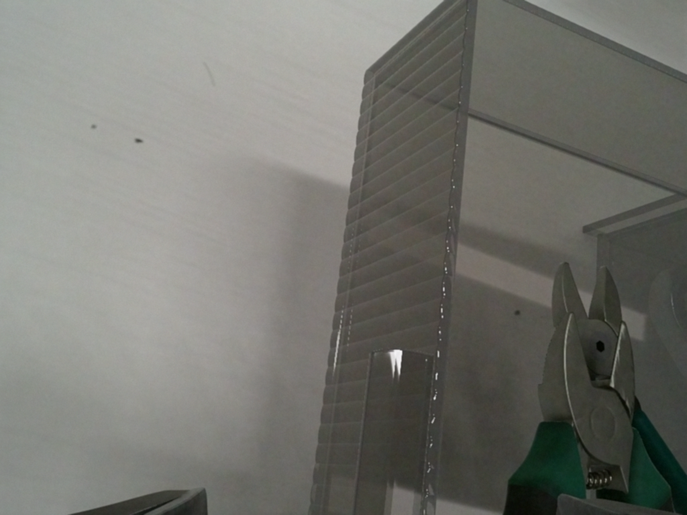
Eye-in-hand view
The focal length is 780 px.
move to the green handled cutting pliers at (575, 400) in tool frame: right: 5.4 cm, then down: 6.2 cm, then forward: 8.7 cm
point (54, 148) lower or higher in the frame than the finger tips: higher
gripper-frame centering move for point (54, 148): left: 9.0 cm, then down: 2.3 cm
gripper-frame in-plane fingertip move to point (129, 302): left: 6.7 cm, then down: 6.3 cm
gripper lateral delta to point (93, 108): left: 8.1 cm
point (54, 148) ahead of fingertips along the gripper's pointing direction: 15.5 cm
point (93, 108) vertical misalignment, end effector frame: down: 1.5 cm
